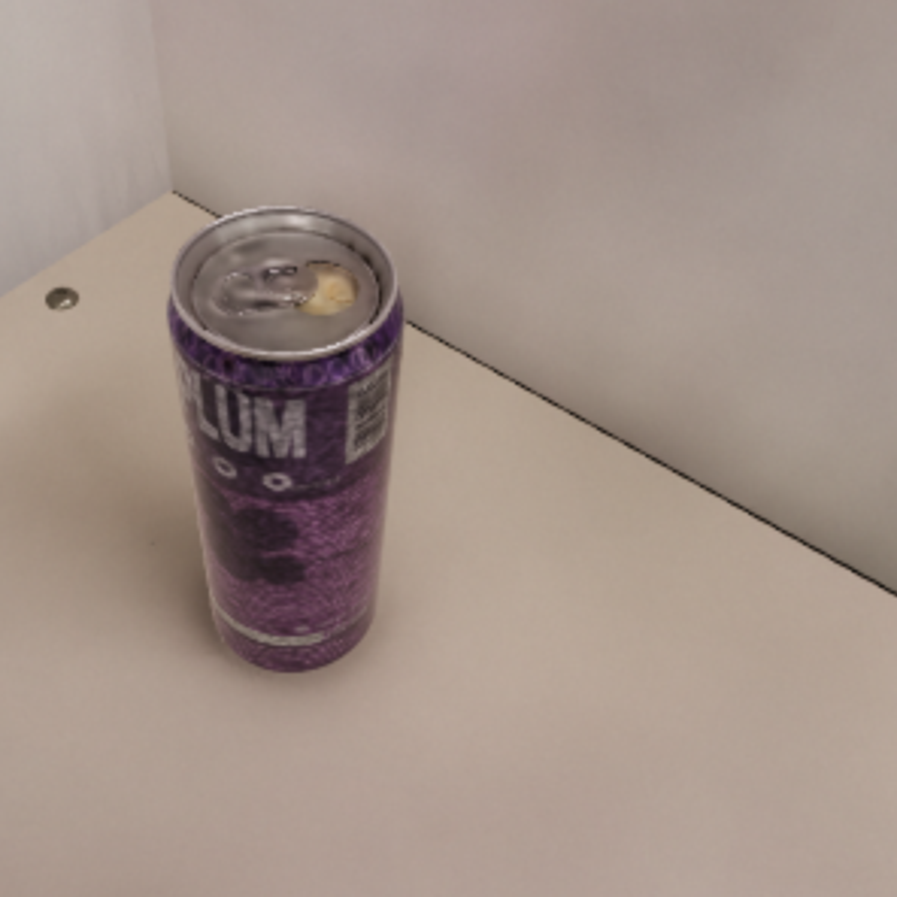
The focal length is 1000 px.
true width of the purple drink can (cm): 5
the purple drink can depth (from camera) (cm): 22
